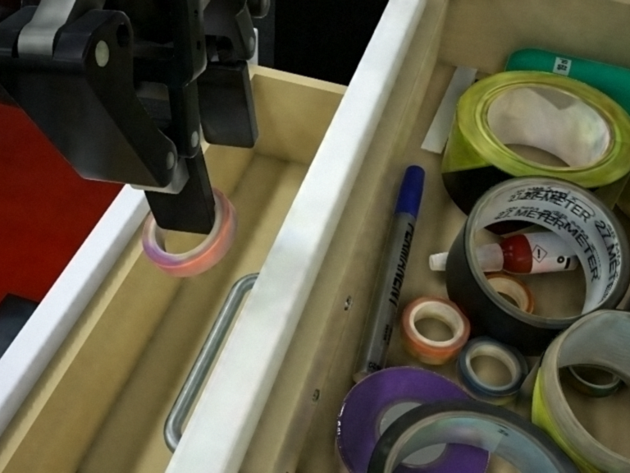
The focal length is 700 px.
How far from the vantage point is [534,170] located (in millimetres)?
422

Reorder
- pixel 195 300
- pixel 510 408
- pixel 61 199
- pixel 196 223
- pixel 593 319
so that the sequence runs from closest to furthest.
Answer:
pixel 196 223 → pixel 593 319 → pixel 510 408 → pixel 195 300 → pixel 61 199

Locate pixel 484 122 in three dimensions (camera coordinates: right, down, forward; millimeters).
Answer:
(107, -72, 448)

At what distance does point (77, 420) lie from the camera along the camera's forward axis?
0.46 meters

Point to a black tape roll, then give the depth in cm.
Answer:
(578, 208), 39.1 cm

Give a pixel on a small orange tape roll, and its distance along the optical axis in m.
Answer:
(454, 314), 0.392 m

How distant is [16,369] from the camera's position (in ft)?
1.33

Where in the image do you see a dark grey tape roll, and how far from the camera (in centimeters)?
[467, 423], 32.0 centimeters

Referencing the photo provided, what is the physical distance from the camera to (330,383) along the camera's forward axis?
0.38 meters

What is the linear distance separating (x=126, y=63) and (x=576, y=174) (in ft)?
1.05

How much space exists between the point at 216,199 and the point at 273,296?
0.05 meters

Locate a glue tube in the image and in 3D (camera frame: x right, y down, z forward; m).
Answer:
(540, 245), at (0.134, 0.005, 0.421)

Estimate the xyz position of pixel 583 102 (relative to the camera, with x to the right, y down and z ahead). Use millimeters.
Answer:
(177, -89, 469)

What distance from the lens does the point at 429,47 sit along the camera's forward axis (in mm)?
461

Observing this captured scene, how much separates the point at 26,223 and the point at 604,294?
4.083 feet

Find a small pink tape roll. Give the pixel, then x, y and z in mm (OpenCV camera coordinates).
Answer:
(192, 259), at (-42, 8, 241)

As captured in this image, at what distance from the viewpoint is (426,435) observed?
320 mm

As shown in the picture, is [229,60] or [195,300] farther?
[195,300]

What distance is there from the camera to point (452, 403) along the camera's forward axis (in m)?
0.32

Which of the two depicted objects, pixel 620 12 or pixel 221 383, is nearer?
pixel 221 383

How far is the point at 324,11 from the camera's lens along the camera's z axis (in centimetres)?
154.7

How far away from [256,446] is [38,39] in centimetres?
16.8
